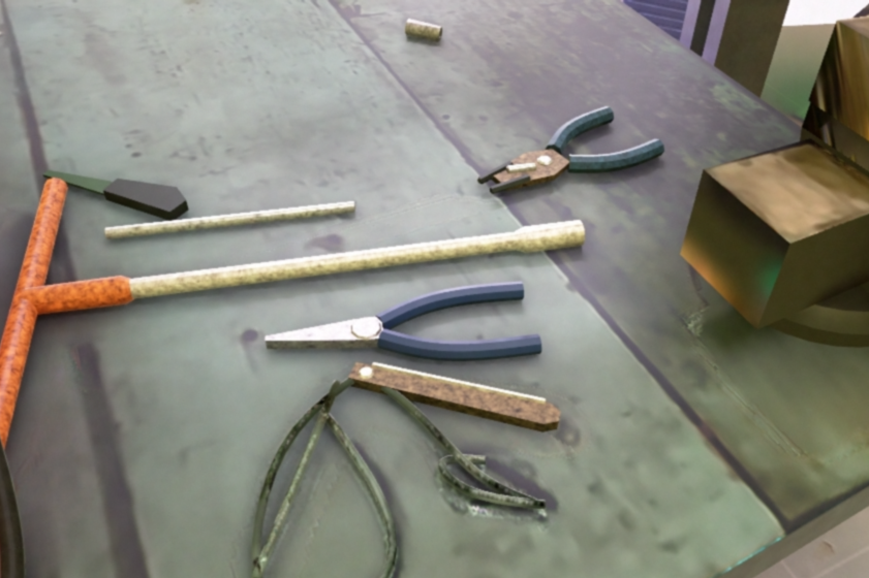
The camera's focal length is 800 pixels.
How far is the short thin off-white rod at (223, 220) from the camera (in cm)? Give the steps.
Actual span ≈ 13.6 cm
Opposite edges: (104, 233), (355, 206)
Span in pixels = √((355 − 104)² + (233 − 206)²) = 252 px
Depth = focal length × actual span / span in pixels = 800 × 13.6 / 252 = 43.2 cm
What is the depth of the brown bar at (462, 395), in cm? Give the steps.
Actual span ≈ 10.0 cm
Opposite edges: (352, 369), (558, 419)
Span in pixels = √((558 − 352)² + (419 − 369)²) = 212 px
Depth = focal length × actual span / span in pixels = 800 × 10.0 / 212 = 37.7 cm
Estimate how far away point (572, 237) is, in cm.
45.9
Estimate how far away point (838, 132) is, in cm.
40.3
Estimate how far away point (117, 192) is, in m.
0.46
